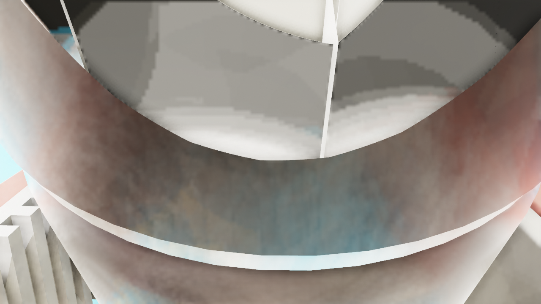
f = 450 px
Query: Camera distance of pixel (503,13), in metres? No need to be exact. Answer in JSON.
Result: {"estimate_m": 0.02}
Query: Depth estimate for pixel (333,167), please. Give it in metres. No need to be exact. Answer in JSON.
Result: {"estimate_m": 0.02}
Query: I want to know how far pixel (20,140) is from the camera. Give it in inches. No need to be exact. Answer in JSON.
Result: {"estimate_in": 1}
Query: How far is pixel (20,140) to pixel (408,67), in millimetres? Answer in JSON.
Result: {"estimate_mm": 19}
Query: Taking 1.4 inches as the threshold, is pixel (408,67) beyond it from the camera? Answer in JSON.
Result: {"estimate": false}
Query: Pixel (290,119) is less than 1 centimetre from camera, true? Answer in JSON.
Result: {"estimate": false}
